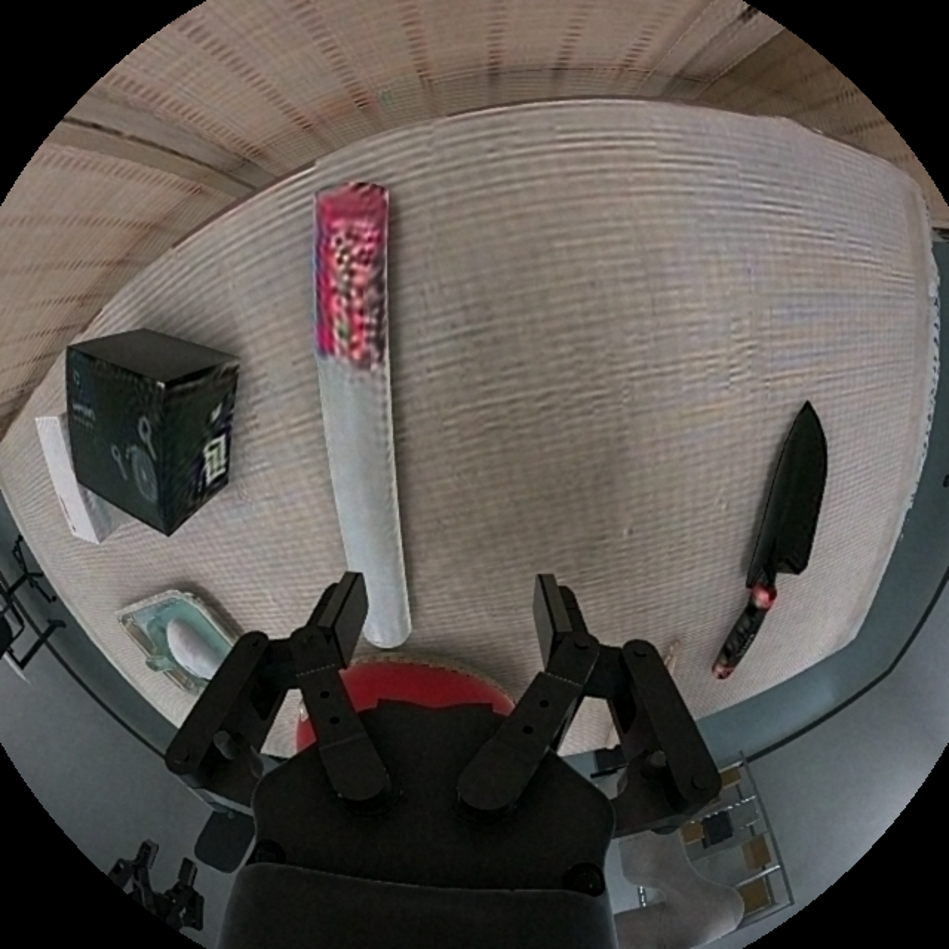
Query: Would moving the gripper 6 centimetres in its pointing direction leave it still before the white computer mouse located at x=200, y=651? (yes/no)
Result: yes
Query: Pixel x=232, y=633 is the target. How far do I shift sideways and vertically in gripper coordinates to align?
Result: left: 25.3 centimetres, down: 17.5 centimetres
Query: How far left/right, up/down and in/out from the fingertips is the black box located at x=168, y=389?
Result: left: 14.8 centimetres, up: 9.0 centimetres, forward: 2.5 centimetres
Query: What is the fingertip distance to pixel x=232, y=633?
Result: 33.1 centimetres
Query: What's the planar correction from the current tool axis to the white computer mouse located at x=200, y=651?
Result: left: 30.6 centimetres, down: 20.3 centimetres
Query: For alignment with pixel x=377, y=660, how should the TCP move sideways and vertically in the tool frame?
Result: left: 7.8 centimetres, down: 16.6 centimetres
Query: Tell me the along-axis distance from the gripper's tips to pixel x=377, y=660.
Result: 10.5 centimetres
